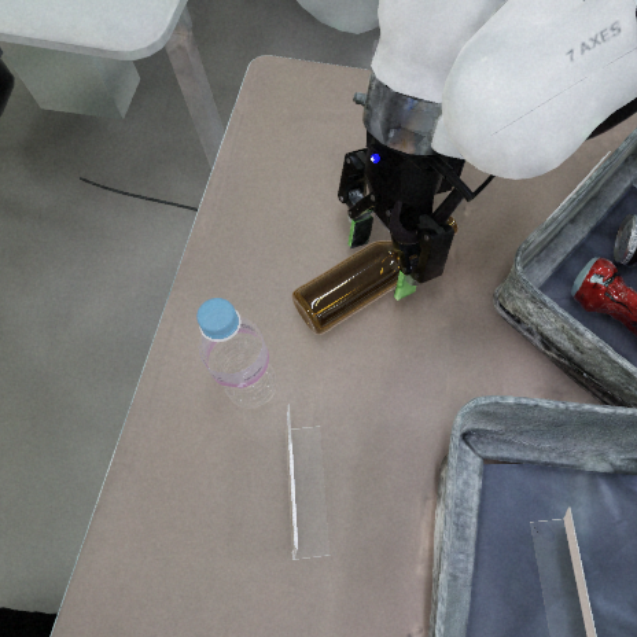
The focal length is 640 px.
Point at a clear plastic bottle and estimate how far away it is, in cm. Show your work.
Position in the image: (236, 365)
Endpoints: (211, 375), (267, 347)
Span in pixels = √((267 − 211)² + (375 − 347)²) = 63 px
Actual span ≈ 5.3 cm
Distance from the camera = focal length × actual span ÷ span in pixels = 640 × 5.3 ÷ 63 = 53.8 cm
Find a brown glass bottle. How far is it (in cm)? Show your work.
Position in the image: (374, 265)
Endpoints: (336, 263), (363, 307)
Span in pixels = √((363 − 336)² + (307 − 263)²) = 52 px
Actual span ≈ 5.3 cm
Distance from the camera = focal length × actual span ÷ span in pixels = 640 × 5.3 ÷ 52 = 65.2 cm
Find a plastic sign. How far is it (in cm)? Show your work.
Position in the image: (312, 541)
Endpoints: (304, 427), (310, 557)
Span in pixels = √((310 − 304)² + (557 − 427)²) = 130 px
Actual span ≈ 12.1 cm
Distance from the camera = focal length × actual span ÷ span in pixels = 640 × 12.1 ÷ 130 = 59.6 cm
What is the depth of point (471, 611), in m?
0.564
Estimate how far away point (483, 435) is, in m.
0.616
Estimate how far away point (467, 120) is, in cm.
38.9
